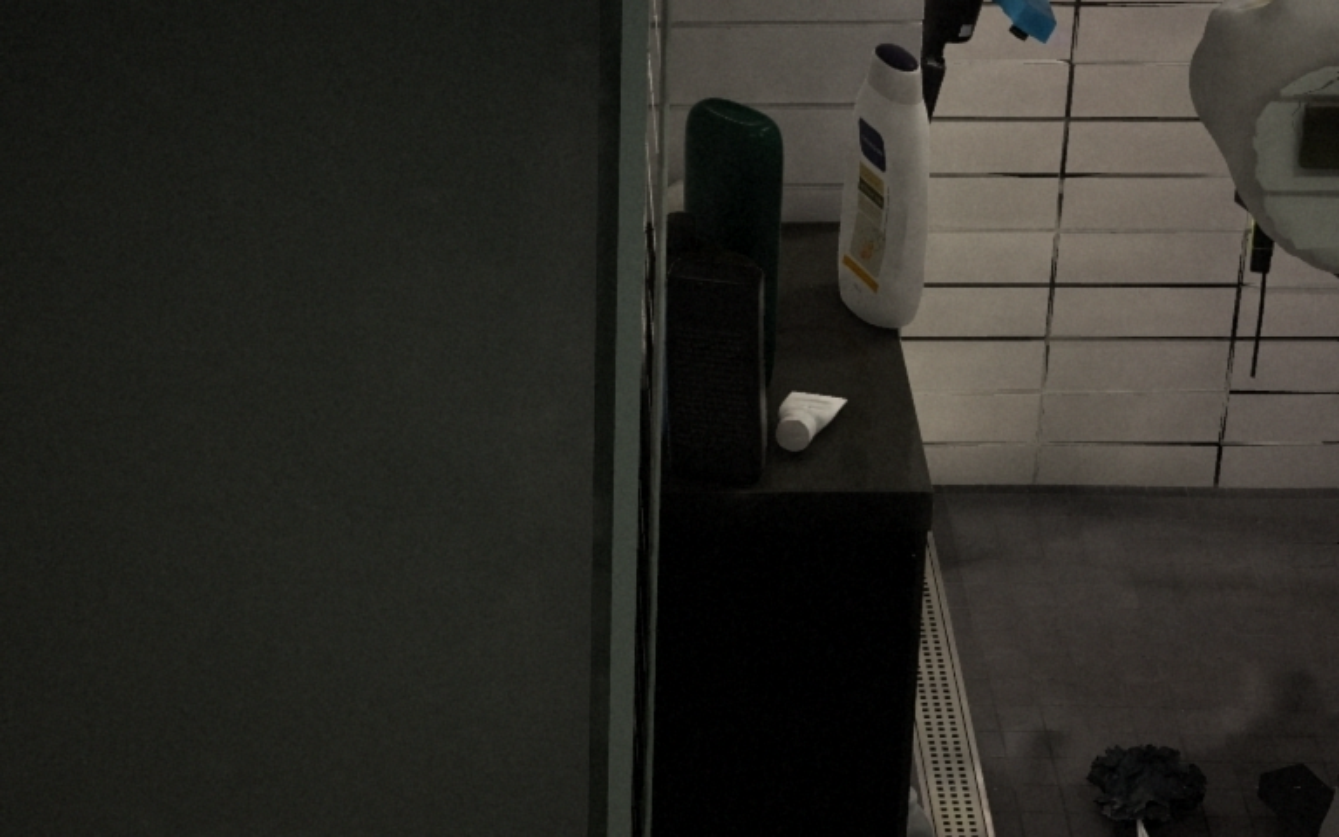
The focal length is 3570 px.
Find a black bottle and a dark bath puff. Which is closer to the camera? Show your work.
Black bottle: pixel (698, 325), depth ≈ 259.3 cm
Dark bath puff: pixel (1141, 797), depth ≈ 381.1 cm
Depths: 259.3 < 381.1
Answer: black bottle
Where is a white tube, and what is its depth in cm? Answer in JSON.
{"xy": [820, 403], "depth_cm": 274.2}
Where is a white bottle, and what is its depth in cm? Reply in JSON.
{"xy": [893, 129], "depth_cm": 278.8}
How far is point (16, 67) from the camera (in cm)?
294.9
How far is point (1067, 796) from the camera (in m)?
3.897
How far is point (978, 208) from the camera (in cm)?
427.3
